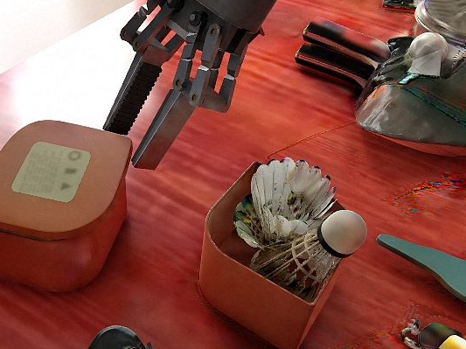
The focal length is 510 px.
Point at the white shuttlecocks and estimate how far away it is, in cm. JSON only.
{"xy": [296, 189], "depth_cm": 39.0}
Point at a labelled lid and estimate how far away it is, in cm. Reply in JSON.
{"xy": [44, 192], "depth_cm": 35.7}
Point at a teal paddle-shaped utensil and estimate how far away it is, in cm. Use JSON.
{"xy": [452, 269], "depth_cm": 39.9}
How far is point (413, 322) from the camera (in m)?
0.39
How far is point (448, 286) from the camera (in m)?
0.39
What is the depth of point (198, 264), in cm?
41.4
